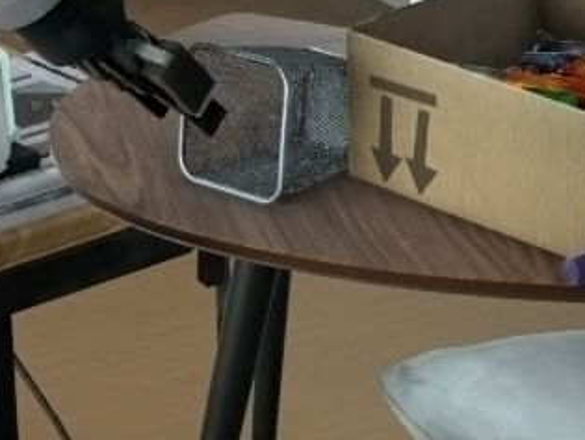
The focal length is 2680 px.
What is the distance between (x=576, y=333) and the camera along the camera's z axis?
235.2 centimetres

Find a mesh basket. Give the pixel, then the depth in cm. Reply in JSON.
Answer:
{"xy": [331, 103], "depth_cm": 180.2}

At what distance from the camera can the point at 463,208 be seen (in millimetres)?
1751

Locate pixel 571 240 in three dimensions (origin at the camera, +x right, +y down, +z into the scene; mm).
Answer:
(174, 13, 1680)

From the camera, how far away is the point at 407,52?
1.748 meters

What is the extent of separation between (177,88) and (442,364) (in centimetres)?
66.6

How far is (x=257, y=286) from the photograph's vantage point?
1.815m

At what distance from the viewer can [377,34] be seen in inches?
71.50

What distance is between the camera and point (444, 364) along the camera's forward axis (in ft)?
7.624

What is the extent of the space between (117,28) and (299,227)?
0.581 ft

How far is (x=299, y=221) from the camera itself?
1.763m

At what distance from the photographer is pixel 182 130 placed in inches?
72.03

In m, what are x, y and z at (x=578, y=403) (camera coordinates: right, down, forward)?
(0.235, 0.151, 2.214)
